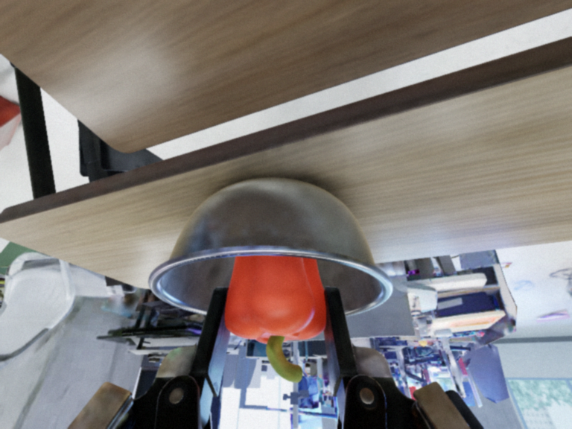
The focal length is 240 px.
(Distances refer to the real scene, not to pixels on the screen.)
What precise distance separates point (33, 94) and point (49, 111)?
1.15 m

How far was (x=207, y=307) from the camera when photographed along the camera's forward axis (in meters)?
0.16

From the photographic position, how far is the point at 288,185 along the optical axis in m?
0.11

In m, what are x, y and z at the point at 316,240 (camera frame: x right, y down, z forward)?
(0.011, 0.010, 0.089)

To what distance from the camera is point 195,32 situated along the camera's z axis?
0.593 ft

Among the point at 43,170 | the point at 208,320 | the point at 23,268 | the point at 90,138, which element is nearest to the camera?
the point at 208,320

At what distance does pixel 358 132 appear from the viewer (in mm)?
98

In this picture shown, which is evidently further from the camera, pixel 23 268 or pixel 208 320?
pixel 23 268

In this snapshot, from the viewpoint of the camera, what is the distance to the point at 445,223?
155 millimetres

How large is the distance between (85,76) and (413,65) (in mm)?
973

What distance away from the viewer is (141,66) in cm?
20.1

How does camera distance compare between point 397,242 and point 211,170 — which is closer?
point 211,170

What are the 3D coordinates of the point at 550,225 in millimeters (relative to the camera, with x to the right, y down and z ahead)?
(170, 7, 155)

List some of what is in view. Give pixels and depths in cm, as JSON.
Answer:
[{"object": "red bell pepper", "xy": [278, 313], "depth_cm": 9.3}, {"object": "silver bowl", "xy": [220, 228], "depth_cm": 9.3}]

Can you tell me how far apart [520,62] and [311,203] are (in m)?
0.09

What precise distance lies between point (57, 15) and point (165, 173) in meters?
0.17

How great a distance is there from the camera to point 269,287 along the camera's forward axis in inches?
3.87

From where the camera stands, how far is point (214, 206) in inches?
4.10
